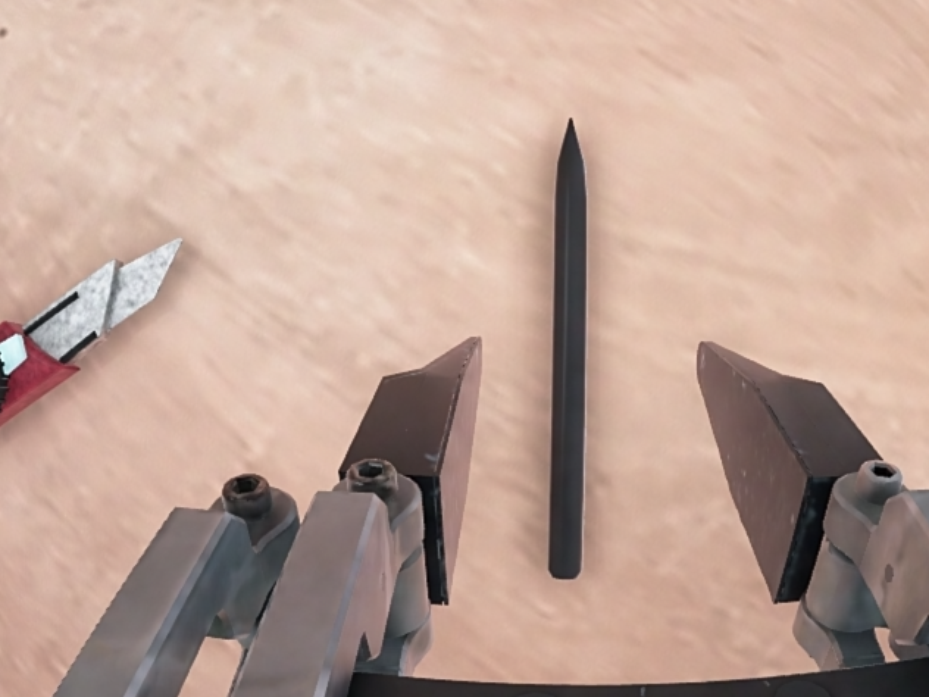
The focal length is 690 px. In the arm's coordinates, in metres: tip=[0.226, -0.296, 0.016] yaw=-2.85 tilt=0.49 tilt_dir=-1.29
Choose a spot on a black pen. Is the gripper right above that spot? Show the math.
Black pen: at (569, 322)
Spot straight below the gripper: (576, 366)
Gap right in the image ≈ -0.002 m
Gap up in the image ≈ 0.011 m
Image right, in the arm's axes = (cos(yaw), sin(yaw)) = (cos(-2.85), sin(-2.85)) = (-0.958, -0.287)
Image up, in the arm's axes = (-sin(yaw), cos(yaw)) = (0.287, -0.958)
Move = gap right × image right + gap up × image up = -0.002 × (-0.958, -0.287) + 0.011 × (0.287, -0.958) = (0.005, -0.010) m
Goal = tip + move = (0.226, -0.296) + (0.005, -0.010) = (0.231, -0.306) m
Length of the move = √(0.005² + (-0.010)²) = 0.011 m
Lined up (within 0.02 m)? 0.011 < 0.02, so yes
